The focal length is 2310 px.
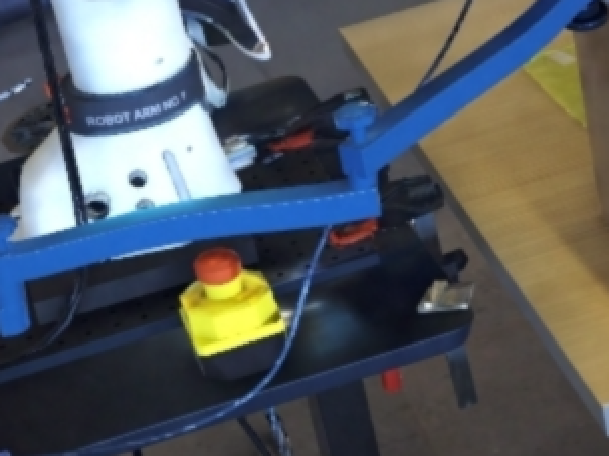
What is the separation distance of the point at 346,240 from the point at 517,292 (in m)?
0.169

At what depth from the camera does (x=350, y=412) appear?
2.261 metres

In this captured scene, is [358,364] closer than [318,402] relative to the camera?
Yes

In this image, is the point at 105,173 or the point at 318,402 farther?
the point at 318,402

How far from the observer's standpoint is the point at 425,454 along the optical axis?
321.2 centimetres

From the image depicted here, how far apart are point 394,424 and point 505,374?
18.4cm

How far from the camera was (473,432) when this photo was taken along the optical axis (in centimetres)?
323.5

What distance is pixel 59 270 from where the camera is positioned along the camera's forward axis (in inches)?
58.20

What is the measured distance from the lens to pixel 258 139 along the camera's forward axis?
2.322 meters

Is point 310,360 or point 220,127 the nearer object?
point 310,360

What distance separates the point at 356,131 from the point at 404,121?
0.127 ft

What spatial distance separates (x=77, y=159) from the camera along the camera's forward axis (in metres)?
2.064

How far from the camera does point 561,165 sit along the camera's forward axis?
7.567 ft

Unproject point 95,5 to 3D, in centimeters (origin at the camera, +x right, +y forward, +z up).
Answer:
(-18.0, 199.2, 19.3)

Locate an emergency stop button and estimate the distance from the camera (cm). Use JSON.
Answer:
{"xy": [236, 306], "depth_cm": 193.2}

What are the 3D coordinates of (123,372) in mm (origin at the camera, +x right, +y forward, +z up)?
(-157, 2004, -125)

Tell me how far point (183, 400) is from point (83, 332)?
0.156m

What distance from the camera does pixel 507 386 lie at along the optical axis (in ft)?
10.891
